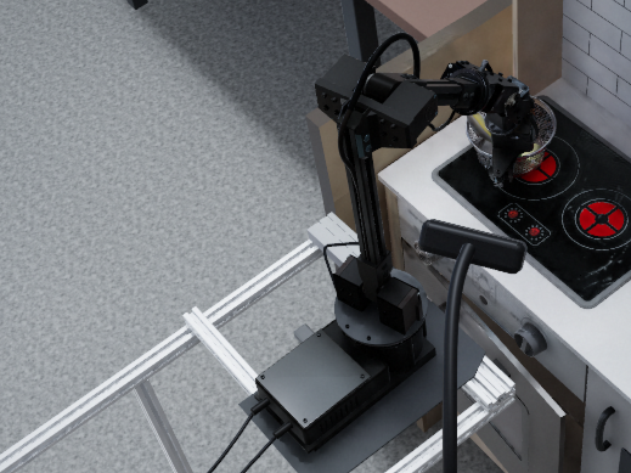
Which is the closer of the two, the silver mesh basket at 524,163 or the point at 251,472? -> The silver mesh basket at 524,163.
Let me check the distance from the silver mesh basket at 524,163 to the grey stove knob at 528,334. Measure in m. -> 0.21 metres.
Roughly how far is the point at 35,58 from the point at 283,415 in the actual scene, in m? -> 1.70 metres.
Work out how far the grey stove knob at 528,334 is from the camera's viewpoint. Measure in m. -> 1.47 metres.
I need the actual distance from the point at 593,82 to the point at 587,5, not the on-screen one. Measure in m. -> 0.12 metres.
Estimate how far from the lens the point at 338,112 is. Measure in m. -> 1.15 metres.
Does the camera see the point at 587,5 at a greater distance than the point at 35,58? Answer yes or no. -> No.
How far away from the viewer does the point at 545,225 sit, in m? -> 1.50 metres.
